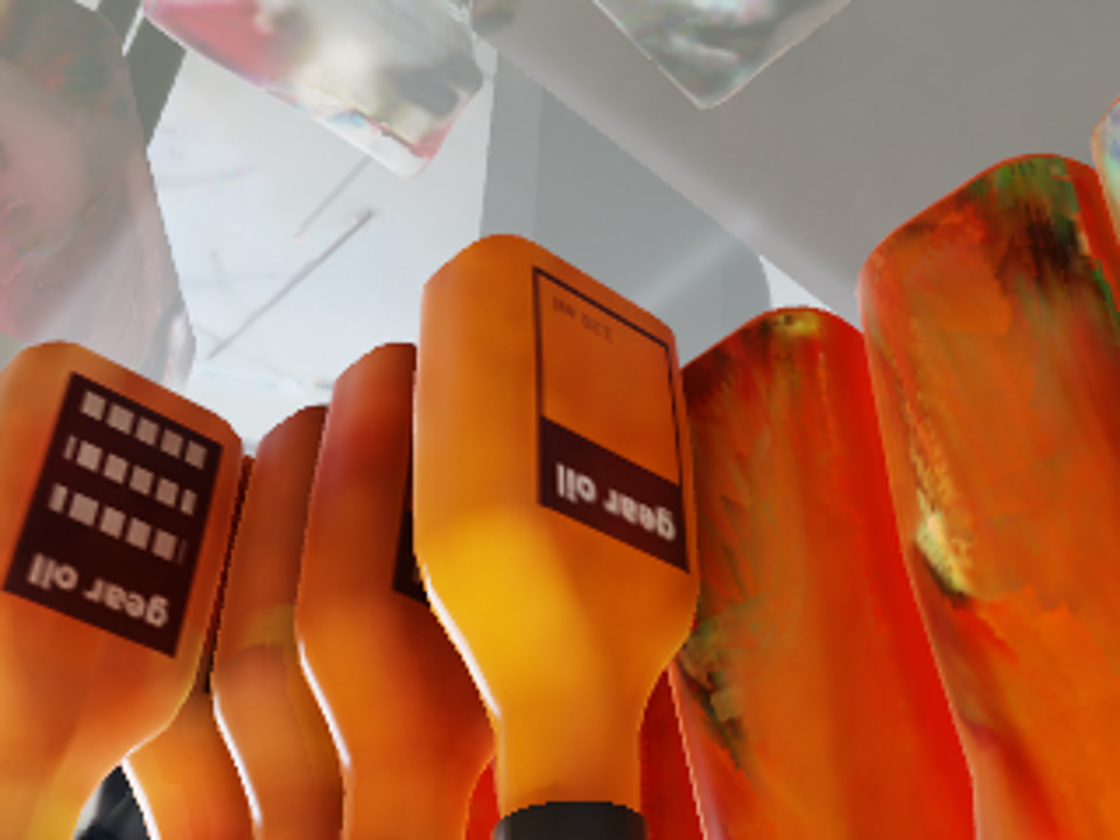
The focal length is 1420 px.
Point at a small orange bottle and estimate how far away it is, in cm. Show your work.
Pixel: (533, 495)
Opposite edges: (448, 637), (689, 637)
Size in pixels = 689 - 448 = 241 px
Actual size ≈ 4.5 cm
Depth = focal length * actual size / size in pixels = 1420 * 4.5 / 241 = 26.5 cm
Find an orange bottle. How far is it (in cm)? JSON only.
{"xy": [103, 505], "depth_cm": 29.5}
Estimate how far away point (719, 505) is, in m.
0.28
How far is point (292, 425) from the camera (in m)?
0.32
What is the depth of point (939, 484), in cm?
24.1
